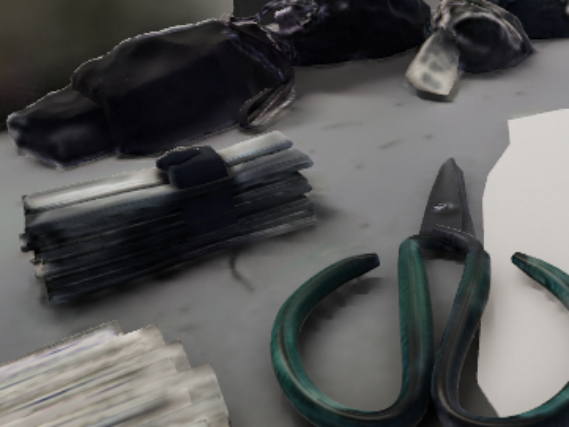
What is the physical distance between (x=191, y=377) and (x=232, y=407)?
0.048ft

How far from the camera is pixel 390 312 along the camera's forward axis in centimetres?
20.7

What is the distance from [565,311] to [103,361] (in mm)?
141

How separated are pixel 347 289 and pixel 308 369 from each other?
4.2cm

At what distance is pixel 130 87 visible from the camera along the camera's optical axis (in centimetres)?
40.3

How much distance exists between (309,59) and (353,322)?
356mm

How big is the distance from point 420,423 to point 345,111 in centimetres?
27.2

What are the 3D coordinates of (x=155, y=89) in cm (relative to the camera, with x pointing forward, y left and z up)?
(40.3, 7.9, 7.8)

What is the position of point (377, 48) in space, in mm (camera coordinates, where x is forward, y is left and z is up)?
(515, -78, 138)

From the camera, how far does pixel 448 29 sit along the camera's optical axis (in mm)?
453

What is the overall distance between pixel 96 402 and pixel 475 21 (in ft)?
1.224

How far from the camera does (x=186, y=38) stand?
463mm

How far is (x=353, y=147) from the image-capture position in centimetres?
34.6

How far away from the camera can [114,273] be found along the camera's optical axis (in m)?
0.247

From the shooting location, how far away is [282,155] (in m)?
0.261

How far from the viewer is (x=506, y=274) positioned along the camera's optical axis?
0.210 metres

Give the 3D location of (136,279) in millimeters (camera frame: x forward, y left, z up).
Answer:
(253, 56, -26)

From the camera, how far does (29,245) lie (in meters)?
0.235
